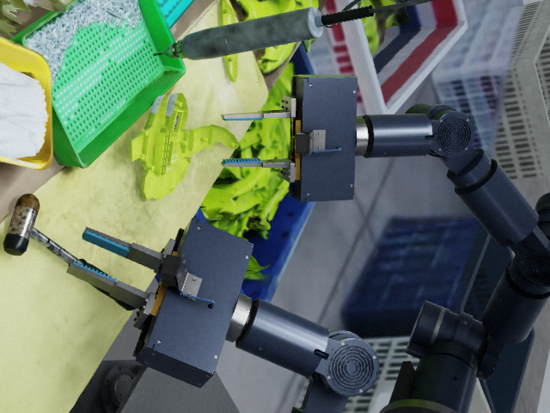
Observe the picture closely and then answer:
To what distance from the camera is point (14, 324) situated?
99.2 cm

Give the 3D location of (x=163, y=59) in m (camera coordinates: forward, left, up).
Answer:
(1.238, 0.137, 0.181)

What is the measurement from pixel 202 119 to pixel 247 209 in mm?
563

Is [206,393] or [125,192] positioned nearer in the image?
[125,192]

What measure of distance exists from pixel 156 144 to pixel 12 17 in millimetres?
250

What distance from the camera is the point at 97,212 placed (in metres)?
1.118

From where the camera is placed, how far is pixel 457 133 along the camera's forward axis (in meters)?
1.348

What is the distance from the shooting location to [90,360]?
108.4 centimetres

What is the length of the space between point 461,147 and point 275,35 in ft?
1.341

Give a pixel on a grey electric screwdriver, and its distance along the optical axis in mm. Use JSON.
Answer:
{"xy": [295, 23], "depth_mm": 1028}

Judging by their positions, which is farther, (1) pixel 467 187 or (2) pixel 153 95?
(1) pixel 467 187

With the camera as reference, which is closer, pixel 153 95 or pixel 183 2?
pixel 153 95

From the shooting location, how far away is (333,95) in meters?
1.275

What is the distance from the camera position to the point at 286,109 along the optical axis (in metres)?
1.281

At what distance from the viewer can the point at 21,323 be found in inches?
39.37

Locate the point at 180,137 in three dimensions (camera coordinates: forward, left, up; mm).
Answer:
(1239, 116, 85)

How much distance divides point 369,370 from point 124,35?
18.88 inches

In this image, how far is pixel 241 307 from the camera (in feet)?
3.397
